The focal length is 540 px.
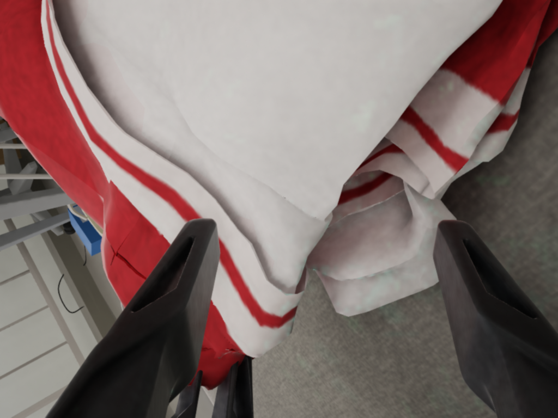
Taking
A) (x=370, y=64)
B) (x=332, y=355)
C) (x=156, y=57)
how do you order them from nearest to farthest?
1. (x=370, y=64)
2. (x=156, y=57)
3. (x=332, y=355)

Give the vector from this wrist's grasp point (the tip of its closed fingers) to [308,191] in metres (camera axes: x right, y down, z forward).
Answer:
(-0.004, -0.006, 0.010)

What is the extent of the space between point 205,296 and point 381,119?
4.3cm

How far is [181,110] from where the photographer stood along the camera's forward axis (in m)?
0.11

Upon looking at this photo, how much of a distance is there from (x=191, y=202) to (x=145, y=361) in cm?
6.3

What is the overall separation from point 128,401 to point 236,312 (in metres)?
0.07

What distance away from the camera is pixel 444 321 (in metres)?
0.18

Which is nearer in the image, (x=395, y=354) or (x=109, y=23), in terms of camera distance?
(x=109, y=23)

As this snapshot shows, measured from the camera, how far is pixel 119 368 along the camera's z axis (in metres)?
0.07

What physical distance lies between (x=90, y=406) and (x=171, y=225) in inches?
2.77

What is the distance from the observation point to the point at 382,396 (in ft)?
0.76

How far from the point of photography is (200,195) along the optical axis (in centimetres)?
12.6

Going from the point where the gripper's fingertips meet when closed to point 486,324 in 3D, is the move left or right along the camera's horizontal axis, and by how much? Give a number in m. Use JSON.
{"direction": "right", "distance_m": 0.018}

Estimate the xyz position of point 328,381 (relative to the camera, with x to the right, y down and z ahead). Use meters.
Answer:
(0.025, 0.086, 0.266)

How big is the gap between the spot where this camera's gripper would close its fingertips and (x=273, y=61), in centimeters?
3.2

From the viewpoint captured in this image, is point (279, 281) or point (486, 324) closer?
point (486, 324)

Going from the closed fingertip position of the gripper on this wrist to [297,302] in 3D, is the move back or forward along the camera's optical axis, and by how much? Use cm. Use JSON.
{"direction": "forward", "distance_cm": 3.5}

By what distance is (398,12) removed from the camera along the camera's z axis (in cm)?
9.0

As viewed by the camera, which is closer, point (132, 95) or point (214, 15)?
point (214, 15)

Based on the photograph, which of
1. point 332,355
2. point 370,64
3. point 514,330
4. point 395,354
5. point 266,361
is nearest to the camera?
point 514,330

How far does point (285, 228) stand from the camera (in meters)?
0.11

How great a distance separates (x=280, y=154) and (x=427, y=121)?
35 millimetres

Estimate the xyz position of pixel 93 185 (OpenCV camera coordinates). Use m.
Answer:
(-0.054, -0.007, 0.156)

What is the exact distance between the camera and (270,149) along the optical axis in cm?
10.4

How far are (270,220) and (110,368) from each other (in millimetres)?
56

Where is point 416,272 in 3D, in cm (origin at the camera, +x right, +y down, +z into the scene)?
(3.5, 1.6, 13.6)

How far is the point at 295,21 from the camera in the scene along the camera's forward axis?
0.10m
